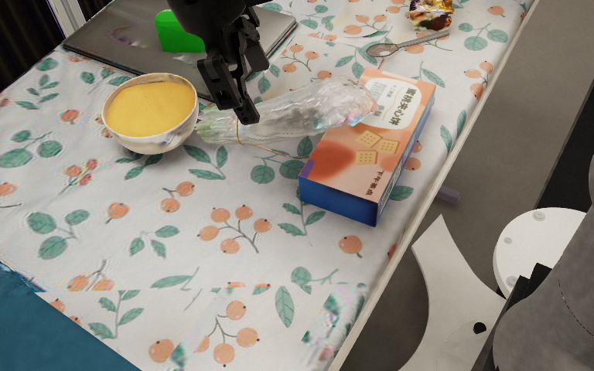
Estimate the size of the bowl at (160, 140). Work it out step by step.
Actual size ≈ 11.8 cm
Opposite edges: (105, 125), (197, 102)
Apparent size = √((197 − 105)² + (125 − 102)²) = 95 px
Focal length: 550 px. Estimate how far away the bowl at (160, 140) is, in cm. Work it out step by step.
Depth = focal length × actual size ÷ apparent size = 550 × 11.8 ÷ 95 = 68.3 cm
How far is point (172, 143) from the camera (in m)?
0.66
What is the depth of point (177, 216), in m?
0.63
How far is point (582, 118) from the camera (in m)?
0.81
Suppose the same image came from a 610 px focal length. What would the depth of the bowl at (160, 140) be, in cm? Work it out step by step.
Depth = focal length × actual size ÷ apparent size = 610 × 11.8 ÷ 95 = 75.8 cm
